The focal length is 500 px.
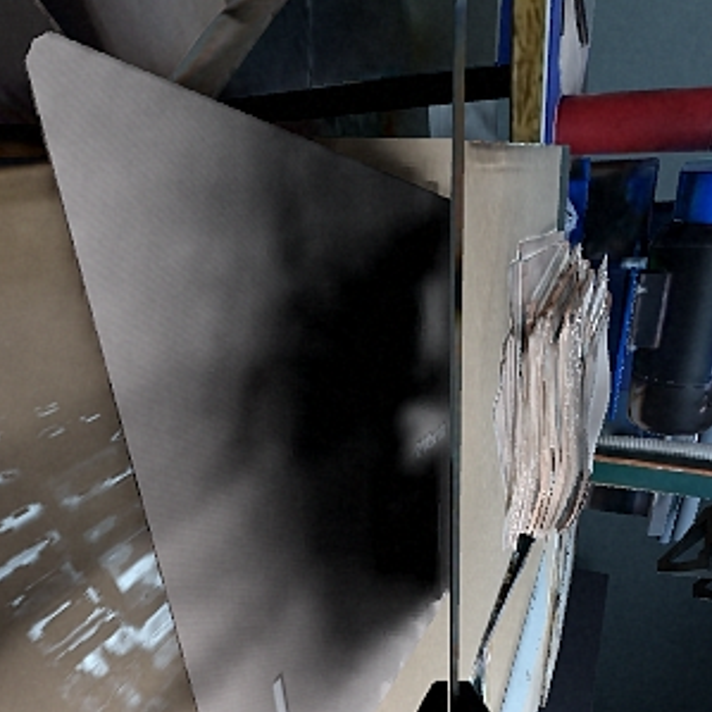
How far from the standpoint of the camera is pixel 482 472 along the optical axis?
335 mm

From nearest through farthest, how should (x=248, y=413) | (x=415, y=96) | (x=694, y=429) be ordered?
(x=248, y=413) < (x=694, y=429) < (x=415, y=96)

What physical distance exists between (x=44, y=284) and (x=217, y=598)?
7.4 centimetres

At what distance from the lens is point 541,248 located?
449 millimetres

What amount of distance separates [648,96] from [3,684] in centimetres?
79.5

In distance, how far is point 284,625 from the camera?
0.142 meters

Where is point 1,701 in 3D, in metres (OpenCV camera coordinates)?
(-0.057, 0.059, 0.083)

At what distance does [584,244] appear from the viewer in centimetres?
78.6

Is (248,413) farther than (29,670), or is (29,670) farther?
(248,413)

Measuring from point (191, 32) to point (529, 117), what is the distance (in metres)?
0.420

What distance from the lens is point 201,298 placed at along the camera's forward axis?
0.408ft

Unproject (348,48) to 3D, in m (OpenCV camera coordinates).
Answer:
(0.037, -0.648, 1.446)

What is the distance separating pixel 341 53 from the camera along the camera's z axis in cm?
145.5

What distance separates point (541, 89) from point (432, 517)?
581 millimetres

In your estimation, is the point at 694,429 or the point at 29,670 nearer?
the point at 29,670

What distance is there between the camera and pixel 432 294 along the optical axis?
23.9 cm

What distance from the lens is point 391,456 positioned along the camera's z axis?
20.4 cm
